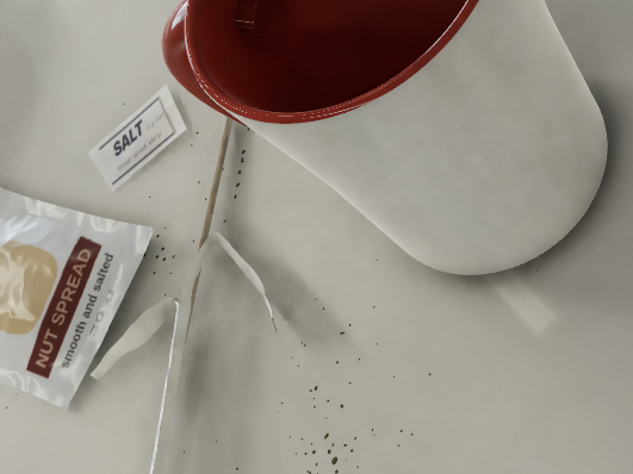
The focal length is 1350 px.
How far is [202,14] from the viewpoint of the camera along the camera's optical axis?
359mm

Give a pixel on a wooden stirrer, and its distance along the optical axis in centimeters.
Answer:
[210, 204], 46.2 centimeters

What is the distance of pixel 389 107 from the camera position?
0.32 meters

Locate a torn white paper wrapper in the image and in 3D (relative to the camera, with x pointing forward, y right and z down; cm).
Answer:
[128, 344], at (44.2, -6.2, 3.6)

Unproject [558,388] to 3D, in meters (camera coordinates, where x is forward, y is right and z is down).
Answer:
(0.379, 0.067, 0.042)

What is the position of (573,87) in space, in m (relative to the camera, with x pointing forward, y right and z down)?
(0.374, 0.071, -0.041)

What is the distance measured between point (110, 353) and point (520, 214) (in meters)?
0.14

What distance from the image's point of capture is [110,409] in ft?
1.49

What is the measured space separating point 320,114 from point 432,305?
0.365 ft

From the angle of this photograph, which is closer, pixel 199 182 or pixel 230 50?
pixel 230 50

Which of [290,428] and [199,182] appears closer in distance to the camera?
[290,428]

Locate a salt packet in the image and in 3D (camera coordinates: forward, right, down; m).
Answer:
(165, 123), at (0.499, -0.056, -0.042)

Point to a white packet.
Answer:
(54, 270)

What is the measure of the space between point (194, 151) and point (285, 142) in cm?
15.7

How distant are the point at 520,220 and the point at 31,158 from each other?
0.23m

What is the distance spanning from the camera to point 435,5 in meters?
0.41

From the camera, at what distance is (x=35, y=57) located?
0.56 metres

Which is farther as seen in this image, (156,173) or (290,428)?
(156,173)

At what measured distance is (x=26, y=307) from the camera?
481 mm

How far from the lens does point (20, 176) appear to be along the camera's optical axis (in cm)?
53.0

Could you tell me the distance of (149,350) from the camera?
0.46m
